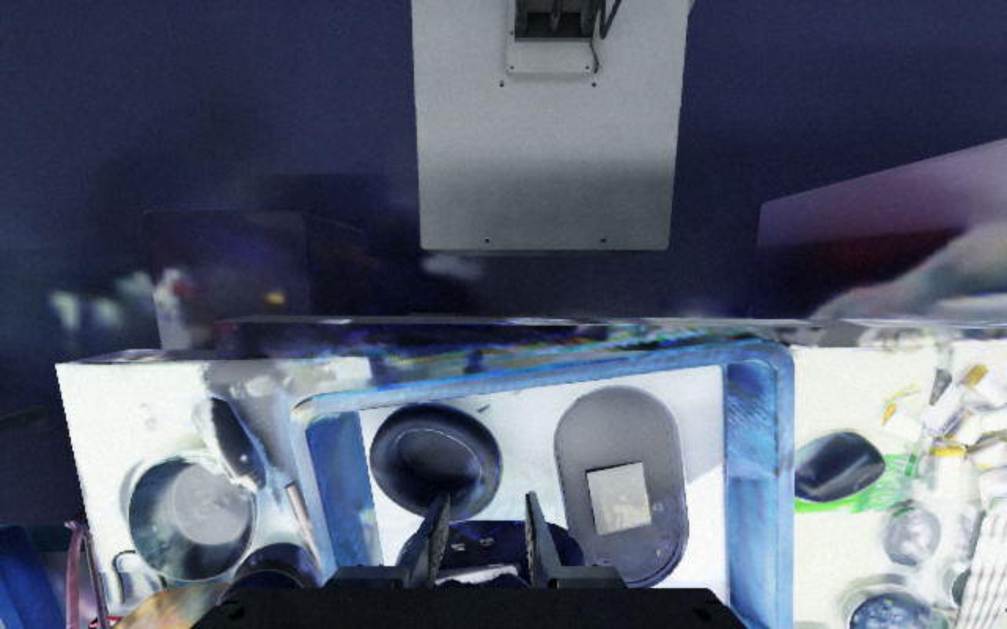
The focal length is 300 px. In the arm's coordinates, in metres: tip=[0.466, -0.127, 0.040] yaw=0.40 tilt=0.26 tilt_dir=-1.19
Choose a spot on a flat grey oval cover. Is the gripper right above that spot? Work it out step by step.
Flat grey oval cover: pixel (593, 445)
Going straight down, the gripper lands at: (490, 476)
Gap right in the picture: about 0.082 m
Gap up in the picture: about 0.009 m
Picture right, in the arm's axes = (cos(yaw), sin(yaw)) = (cos(0.40), sin(0.40)) = (0.921, 0.389)
Picture up, in the arm's axes = (-sin(yaw), cos(yaw)) = (-0.389, 0.921)
Move = gap right * picture right + gap up * picture up = 0.082 * (0.921, 0.389) + 0.009 * (-0.389, 0.921) = (0.072, 0.040) m
New position = tip + move = (0.466, -0.127) + (0.072, 0.040) = (0.538, -0.087) m
Distance to move = sqrt(0.072^2 + 0.040^2) = 0.082 m
Lined up (within 0.02 m)? 0.082 >= 0.02, so no
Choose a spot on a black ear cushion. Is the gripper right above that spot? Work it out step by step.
Black ear cushion: pixel (422, 459)
Going straight down, the gripper lands at: (490, 476)
Gap right in the picture: about -0.055 m
Gap up in the picture: about -0.003 m
Picture right, in the arm's axes = (cos(yaw), sin(yaw)) = (cos(0.40), sin(0.40)) = (0.921, 0.389)
Picture up, in the arm's axes = (-sin(yaw), cos(yaw)) = (-0.389, 0.921)
Move = gap right * picture right + gap up * picture up = -0.055 * (0.921, 0.389) + (-0.003) * (-0.389, 0.921) = (-0.049, -0.024) m
New position = tip + move = (0.466, -0.127) + (-0.049, -0.024) = (0.417, -0.151) m
Distance to move = sqrt((-0.049)^2 + (-0.024)^2) = 0.055 m
Lined up (within 0.02 m)? 0.055 >= 0.02, so no
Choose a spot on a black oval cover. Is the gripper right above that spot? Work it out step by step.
Black oval cover: pixel (822, 470)
Going straight down, the gripper lands at: (490, 476)
Gap right in the picture: about 0.266 m
Gap up in the picture: about -0.012 m
Picture right, in the arm's axes = (cos(yaw), sin(yaw)) = (cos(0.40), sin(0.40)) = (0.921, 0.389)
Picture up, in the arm's axes = (-sin(yaw), cos(yaw)) = (-0.389, 0.921)
Move = gap right * picture right + gap up * picture up = 0.266 * (0.921, 0.389) + (-0.012) * (-0.389, 0.921) = (0.250, 0.092) m
New position = tip + move = (0.466, -0.127) + (0.250, 0.092) = (0.716, -0.035) m
Distance to move = sqrt(0.250^2 + 0.092^2) = 0.266 m
Lined up (within 0.02 m)? 0.266 >= 0.02, so no
